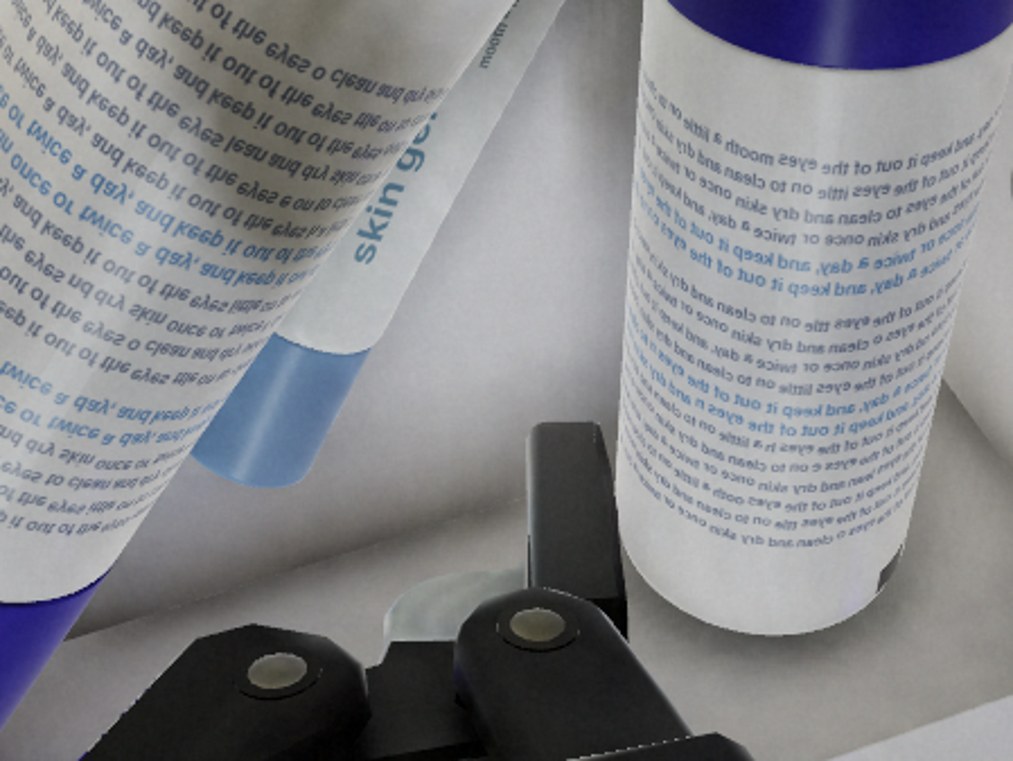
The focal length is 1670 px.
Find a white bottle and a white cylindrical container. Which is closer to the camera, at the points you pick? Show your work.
White bottle: pixel (779, 238), depth ≈ 16.2 cm
White cylindrical container: pixel (46, 213), depth ≈ 13.6 cm
Compare the depths: 13.6 < 16.2
Answer: white cylindrical container
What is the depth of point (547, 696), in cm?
11.2
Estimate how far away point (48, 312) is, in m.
0.140
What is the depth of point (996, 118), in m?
0.164
